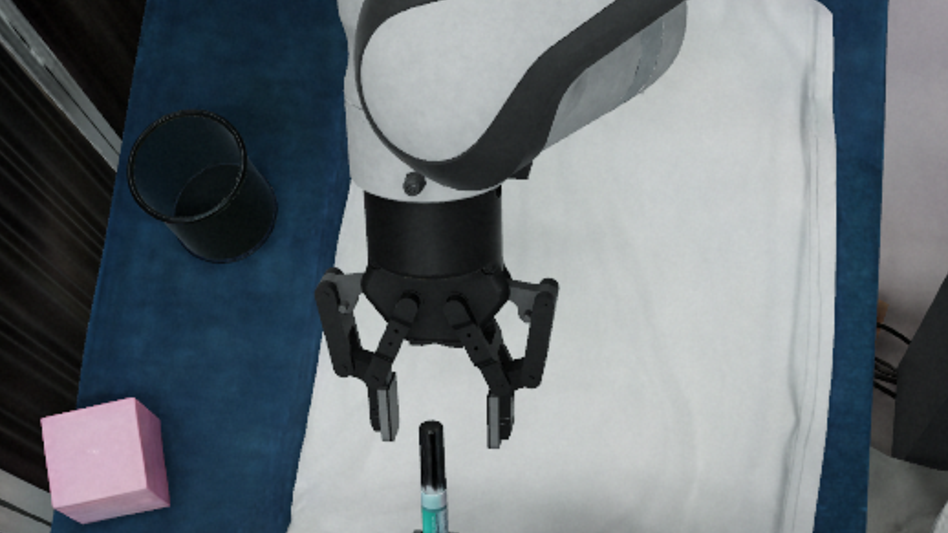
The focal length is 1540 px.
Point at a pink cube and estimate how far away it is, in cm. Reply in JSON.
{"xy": [107, 455], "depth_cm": 111.1}
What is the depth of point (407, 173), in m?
0.787
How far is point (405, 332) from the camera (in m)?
0.865
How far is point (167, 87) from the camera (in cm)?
126.1
